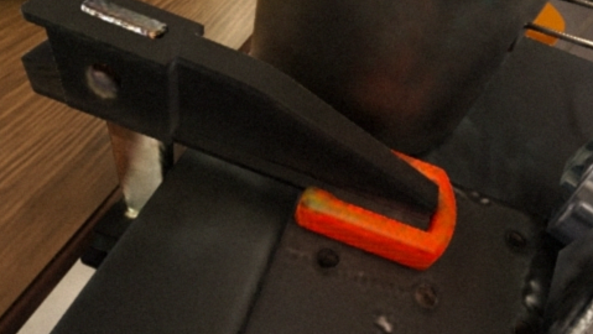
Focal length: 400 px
Check whether the distance from the camera to pixel (266, 292) exceeds 2 inches.
[A] Yes
[B] No
[A] Yes
Measure how far pixel (209, 128) and the black orange clamp seen at (399, 196) are from each other.
[A] 0.9 inches
[B] 1.9 inches
[B] 1.9 inches
Find the depth of the black orange clamp seen at (399, 196).
[A] 3.8 inches
[B] 35.5 inches
[C] 7.9 inches
[D] 16.8 inches
[A] 3.8 inches
Let me know the depth of pixel (76, 175).
[A] 24.6 inches
[B] 9.5 inches
[C] 15.3 inches
[D] 5.9 inches
[D] 5.9 inches
How far away from the viewer does pixel (450, 15) sit?
[A] 15.7 inches
[B] 33.5 inches
[C] 7.4 inches
[D] 3.5 inches
[D] 3.5 inches
Which object has the greater depth, pixel (281, 191) or pixel (207, 78)?
[A] pixel (207, 78)
[B] pixel (281, 191)
[B] pixel (281, 191)
What's the distance between pixel (390, 97) and pixel (281, 191)?
[A] 1.7 inches
[B] 0.4 inches
[C] 3.3 inches
[D] 0.8 inches
[A] 1.7 inches
Give me the direct distance from pixel (450, 15) to pixel (266, 292).
[A] 21.3 inches
[B] 3.0 inches
[C] 5.8 inches
[D] 11.1 inches
[B] 3.0 inches
